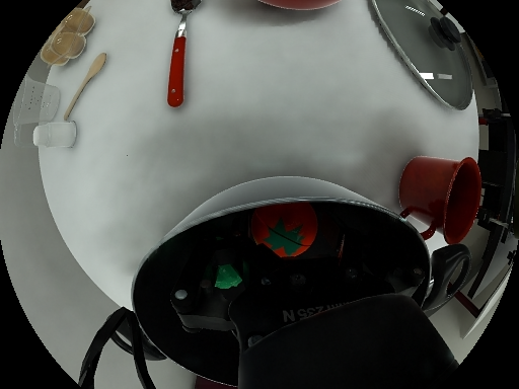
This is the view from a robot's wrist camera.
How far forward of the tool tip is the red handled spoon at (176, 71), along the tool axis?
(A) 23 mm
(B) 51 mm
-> A
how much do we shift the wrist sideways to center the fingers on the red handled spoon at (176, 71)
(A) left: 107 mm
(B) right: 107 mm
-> A
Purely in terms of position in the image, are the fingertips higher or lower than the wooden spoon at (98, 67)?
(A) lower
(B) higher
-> A
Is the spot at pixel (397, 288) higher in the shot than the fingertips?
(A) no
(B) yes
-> A
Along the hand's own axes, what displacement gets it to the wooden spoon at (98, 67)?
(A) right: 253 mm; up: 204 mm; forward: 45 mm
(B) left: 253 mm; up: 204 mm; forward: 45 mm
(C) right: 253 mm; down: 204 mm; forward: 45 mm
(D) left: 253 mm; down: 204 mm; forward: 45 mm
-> B
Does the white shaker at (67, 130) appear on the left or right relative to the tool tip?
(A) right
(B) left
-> B
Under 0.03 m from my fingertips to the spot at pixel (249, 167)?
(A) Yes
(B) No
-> B
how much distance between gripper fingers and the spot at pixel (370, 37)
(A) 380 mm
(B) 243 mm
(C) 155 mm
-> B
